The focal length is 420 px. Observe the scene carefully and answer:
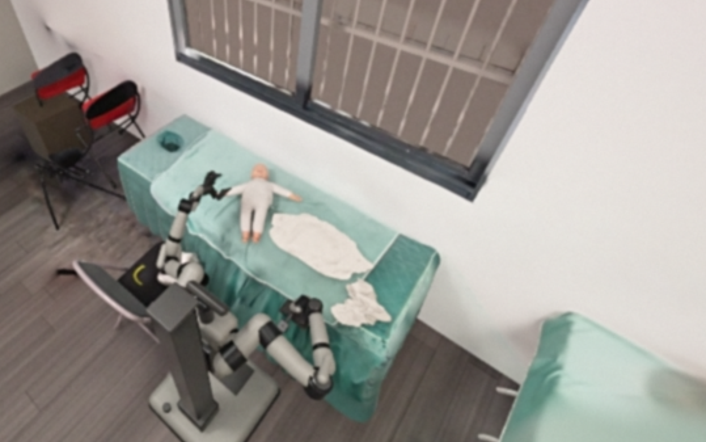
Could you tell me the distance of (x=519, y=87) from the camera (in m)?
1.629

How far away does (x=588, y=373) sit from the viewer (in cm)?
197.1

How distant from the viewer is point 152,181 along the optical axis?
2.173m

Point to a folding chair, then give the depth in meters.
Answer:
(123, 291), 1.716 meters

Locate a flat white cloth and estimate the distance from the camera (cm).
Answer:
[312, 236], 215.0 cm

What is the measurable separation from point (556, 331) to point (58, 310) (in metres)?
2.569

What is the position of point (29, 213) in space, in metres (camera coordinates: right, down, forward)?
(-2.355, -0.024, 2.563)

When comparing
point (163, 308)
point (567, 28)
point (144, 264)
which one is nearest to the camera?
point (163, 308)

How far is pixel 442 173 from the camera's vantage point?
2.000 metres

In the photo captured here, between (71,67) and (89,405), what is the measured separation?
2348 millimetres

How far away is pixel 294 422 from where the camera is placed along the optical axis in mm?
2252

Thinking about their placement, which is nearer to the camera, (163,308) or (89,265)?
(163,308)

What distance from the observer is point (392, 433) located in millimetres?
2351

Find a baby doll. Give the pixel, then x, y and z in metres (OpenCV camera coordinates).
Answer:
(262, 196), at (-0.480, -0.130, 2.144)

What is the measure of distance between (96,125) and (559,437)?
9.456ft

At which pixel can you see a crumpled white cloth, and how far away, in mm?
[364, 299], 1953 mm

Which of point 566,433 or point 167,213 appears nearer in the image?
point 566,433

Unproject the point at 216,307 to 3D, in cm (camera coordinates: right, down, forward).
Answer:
(-46.3, 29.2, 138.0)

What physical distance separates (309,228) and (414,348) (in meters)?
0.964

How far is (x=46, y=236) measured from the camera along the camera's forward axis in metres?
2.490

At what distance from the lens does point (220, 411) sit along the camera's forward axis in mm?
2013
